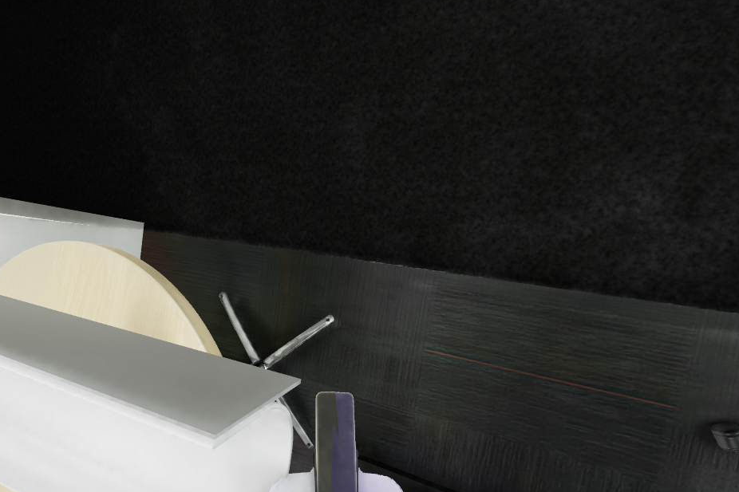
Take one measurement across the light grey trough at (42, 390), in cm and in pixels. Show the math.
Physical span ≈ 6.1 cm
Endpoints: (14, 491), (64, 312)
Apparent span = √((64 - 14)² + (491 - 312)²) = 186 px
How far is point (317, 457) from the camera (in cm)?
9.7
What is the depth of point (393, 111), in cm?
109.4
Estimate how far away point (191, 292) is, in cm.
139.1
